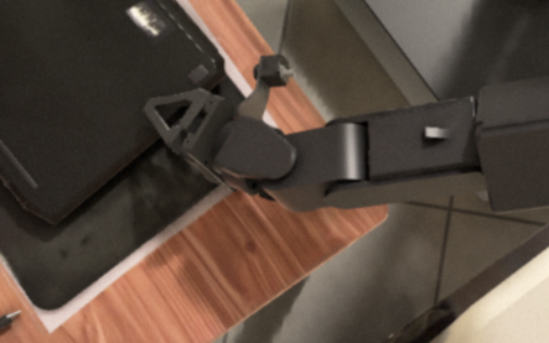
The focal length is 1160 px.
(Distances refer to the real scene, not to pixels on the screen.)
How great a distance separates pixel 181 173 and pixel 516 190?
1.274 ft

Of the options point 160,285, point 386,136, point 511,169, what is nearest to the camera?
point 511,169

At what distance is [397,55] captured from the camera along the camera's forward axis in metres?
1.889

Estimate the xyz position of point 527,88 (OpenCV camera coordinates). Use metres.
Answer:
(0.223, -0.073, 1.027)

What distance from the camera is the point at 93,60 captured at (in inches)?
48.76

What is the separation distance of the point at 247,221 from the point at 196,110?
149 millimetres

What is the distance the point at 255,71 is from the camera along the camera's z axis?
3.848 ft

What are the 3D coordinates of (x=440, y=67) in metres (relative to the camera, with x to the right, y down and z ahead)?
(0.263, -0.165, 1.834)

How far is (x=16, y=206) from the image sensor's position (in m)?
1.243

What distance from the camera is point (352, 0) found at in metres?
1.944

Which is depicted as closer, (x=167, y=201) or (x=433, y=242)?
(x=167, y=201)

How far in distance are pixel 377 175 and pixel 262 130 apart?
0.127 metres

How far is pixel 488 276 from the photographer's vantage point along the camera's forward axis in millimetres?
1586

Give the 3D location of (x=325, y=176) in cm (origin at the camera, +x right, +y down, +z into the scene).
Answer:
(4.7, 0.5, 106.4)

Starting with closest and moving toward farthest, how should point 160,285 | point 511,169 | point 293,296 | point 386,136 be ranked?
point 511,169
point 386,136
point 160,285
point 293,296

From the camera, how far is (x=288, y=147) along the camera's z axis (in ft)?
3.551

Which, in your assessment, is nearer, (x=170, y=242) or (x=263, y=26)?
(x=170, y=242)

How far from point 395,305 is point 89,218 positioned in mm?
891

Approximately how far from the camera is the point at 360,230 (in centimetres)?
121.0

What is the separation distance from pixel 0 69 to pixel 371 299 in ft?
3.133

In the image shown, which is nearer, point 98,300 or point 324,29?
point 98,300

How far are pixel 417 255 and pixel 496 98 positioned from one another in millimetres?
1017

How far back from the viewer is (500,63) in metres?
1.828
